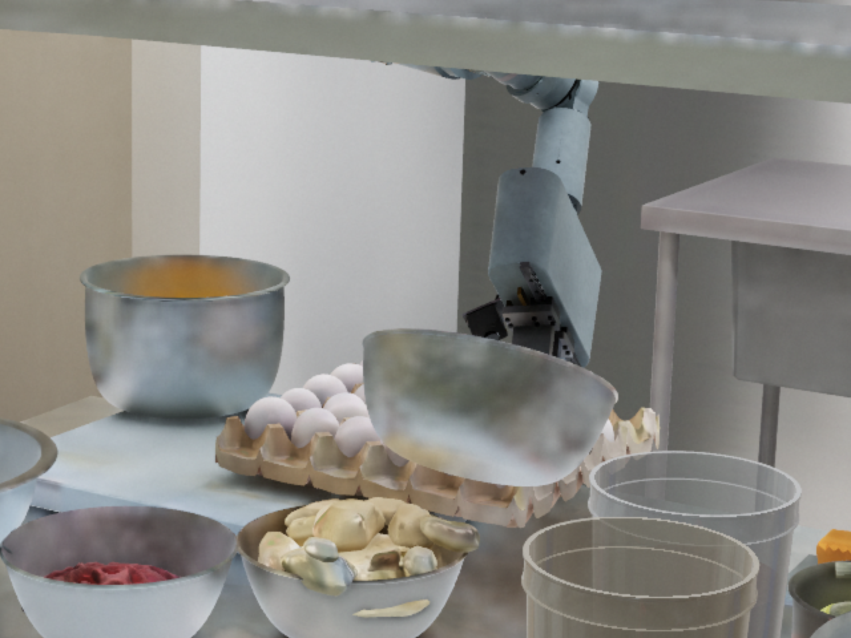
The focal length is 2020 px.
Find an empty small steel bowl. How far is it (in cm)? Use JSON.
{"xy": [436, 391], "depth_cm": 131.5}
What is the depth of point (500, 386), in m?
1.307
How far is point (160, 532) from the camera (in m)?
1.528
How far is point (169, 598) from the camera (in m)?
1.390
